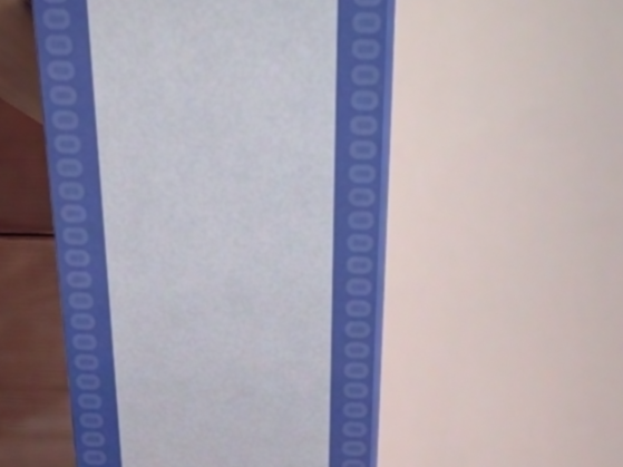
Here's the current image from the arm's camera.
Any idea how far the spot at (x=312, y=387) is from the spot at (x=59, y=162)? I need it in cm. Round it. 4 centimeters
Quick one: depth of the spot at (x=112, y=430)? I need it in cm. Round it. 10 centimeters
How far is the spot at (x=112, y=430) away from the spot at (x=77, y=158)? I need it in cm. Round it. 3 centimeters
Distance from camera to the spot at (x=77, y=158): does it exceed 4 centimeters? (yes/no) yes
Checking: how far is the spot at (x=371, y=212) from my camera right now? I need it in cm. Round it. 9 centimeters
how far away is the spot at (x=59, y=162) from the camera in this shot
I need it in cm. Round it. 9 centimeters
